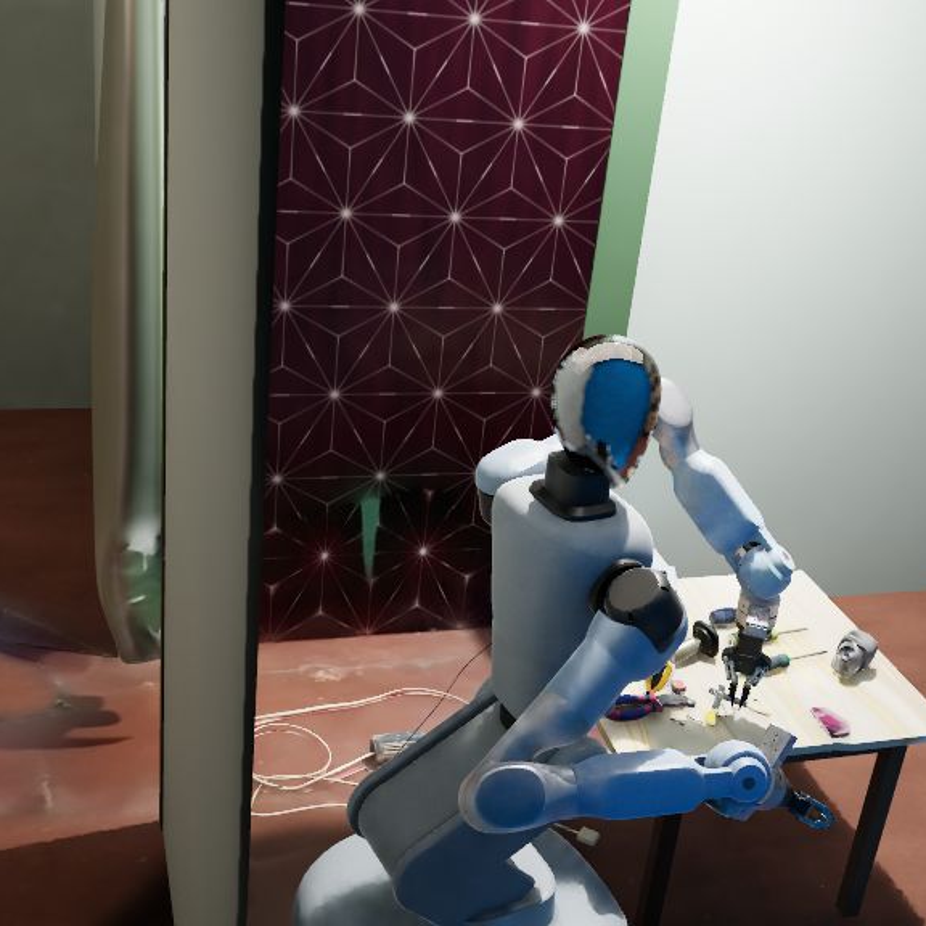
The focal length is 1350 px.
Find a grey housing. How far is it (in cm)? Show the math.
Pixel: (860, 653)
Edge pixels: (842, 678), (864, 633)
Size in the image = sqrt((864 - 842)**2 + (678 - 633)**2) = 50 px
Actual size ~ 10.6 cm
Depth = focal length * actual size / size in the image = 1350 * 10.6 / 50 = 286.2 cm
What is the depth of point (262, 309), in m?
1.278
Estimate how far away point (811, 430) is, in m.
3.782
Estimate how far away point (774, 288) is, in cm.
354.0
